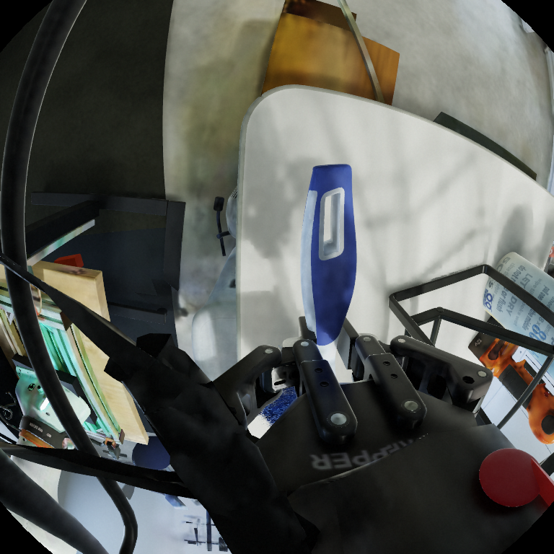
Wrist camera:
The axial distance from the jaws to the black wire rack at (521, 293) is 1.1 inches.
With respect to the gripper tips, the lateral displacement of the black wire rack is 10.6 inches right.
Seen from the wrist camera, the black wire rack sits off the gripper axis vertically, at 0.3 inches up.
